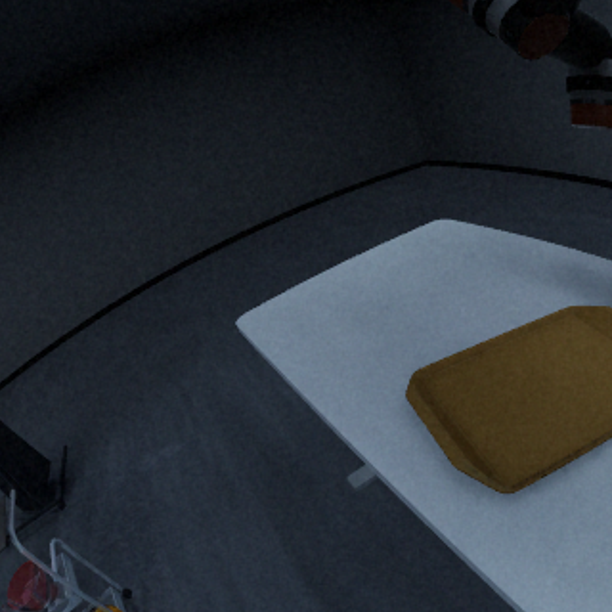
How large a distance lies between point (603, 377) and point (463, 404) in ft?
0.79

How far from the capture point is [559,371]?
0.61 meters

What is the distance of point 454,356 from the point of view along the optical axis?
71.9 cm

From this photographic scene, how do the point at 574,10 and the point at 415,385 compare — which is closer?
the point at 574,10

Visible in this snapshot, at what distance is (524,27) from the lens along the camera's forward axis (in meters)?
0.39

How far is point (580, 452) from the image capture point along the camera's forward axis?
0.45 meters

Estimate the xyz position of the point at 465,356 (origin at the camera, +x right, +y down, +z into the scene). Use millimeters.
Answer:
(284, 85, 718)

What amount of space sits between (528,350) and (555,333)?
7.6 centimetres

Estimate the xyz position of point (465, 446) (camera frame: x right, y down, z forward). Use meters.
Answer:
(0.219, 0.190, 0.531)

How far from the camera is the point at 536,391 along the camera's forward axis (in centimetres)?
58.9

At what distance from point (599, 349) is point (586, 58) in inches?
19.84

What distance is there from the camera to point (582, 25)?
1.442 feet

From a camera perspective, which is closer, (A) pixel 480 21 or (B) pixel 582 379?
(A) pixel 480 21

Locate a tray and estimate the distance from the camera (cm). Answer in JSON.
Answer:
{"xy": [559, 398], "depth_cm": 55.7}

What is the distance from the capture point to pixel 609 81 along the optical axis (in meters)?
0.53

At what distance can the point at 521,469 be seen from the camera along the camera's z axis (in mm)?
476

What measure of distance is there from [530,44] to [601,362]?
51.3 centimetres

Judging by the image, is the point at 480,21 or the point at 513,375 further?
the point at 513,375
